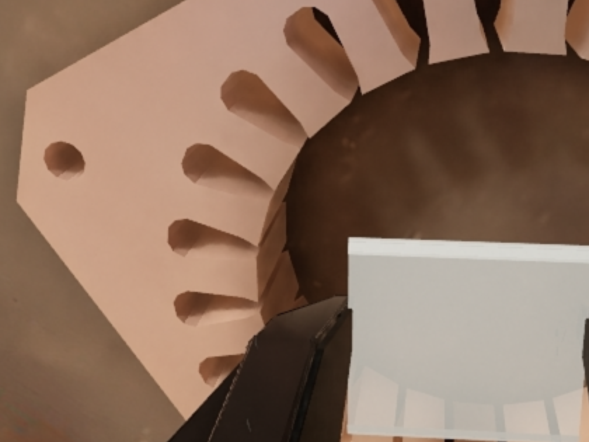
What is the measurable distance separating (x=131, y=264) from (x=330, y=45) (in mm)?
50

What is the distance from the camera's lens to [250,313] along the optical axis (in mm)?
119

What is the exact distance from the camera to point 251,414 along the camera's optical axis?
0.066 meters

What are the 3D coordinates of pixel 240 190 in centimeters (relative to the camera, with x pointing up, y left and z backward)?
(0.5, 0.9, -11.0)

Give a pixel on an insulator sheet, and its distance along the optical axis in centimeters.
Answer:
(435,310), 9.9 centimeters

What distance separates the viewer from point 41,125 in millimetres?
110

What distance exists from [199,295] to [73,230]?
25mm

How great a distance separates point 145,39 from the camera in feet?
0.328

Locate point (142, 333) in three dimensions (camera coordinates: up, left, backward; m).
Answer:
(-0.020, 0.026, -0.125)

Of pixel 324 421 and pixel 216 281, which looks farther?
pixel 216 281

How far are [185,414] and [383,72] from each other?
7.6cm

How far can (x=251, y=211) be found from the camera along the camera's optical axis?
10.9cm

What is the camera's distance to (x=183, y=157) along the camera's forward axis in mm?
107

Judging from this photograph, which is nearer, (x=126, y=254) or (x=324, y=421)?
(x=324, y=421)

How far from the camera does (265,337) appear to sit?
0.255 ft

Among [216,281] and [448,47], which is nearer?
[448,47]

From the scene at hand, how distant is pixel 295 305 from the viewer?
0.458 feet

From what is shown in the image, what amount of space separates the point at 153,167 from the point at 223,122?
14 mm
